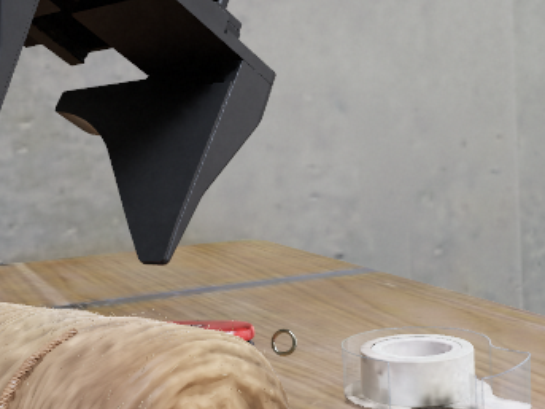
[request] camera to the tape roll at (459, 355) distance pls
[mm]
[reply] 378
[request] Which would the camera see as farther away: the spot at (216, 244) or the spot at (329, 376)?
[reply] spot at (216, 244)
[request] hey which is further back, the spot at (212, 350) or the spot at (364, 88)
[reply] spot at (364, 88)
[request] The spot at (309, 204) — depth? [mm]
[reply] 928
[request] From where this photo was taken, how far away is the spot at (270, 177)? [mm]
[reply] 912
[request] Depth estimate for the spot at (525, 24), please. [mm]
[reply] 1011
